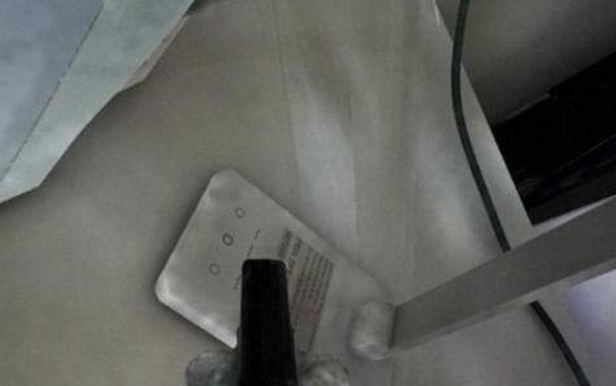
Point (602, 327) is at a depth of 109.4 centimeters.
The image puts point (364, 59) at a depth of 54.4 centimeters.
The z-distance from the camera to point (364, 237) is 41.9 centimeters.
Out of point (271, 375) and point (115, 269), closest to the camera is point (271, 375).
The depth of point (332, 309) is 33.8 centimeters.
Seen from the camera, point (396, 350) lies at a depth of 31.4 centimeters.
